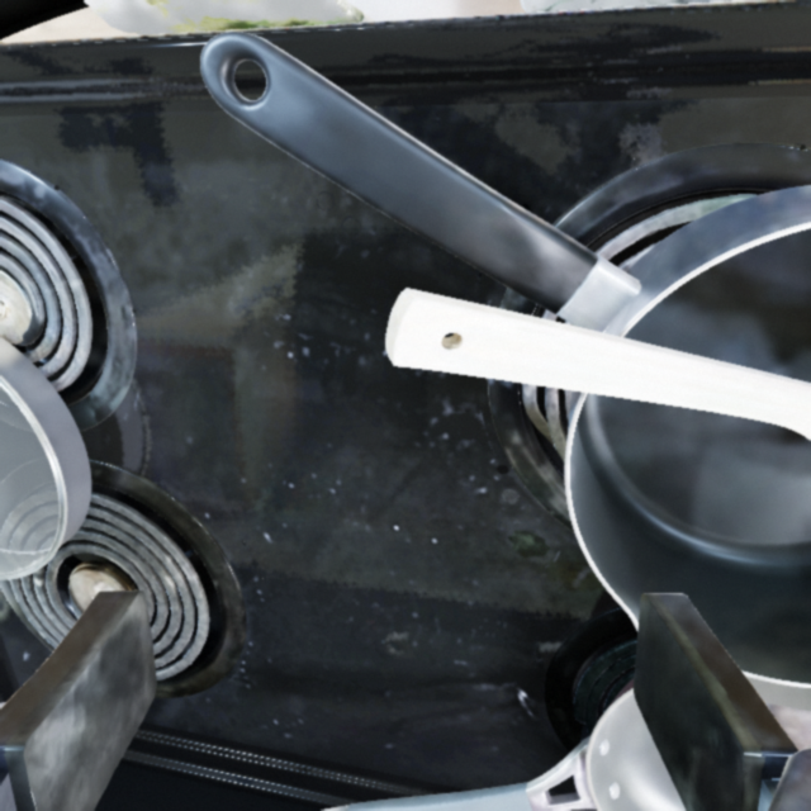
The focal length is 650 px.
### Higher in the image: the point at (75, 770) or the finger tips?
The finger tips.

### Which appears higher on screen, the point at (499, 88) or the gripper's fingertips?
The point at (499, 88).

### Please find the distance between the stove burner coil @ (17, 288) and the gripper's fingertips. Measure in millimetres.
Approximately 404 millimeters.

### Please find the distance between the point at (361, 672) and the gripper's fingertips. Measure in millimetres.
Approximately 412 millimeters.

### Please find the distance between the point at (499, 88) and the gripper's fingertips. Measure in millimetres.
Approximately 276 millimeters.

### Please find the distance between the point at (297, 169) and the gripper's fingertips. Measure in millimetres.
Approximately 292 millimeters.

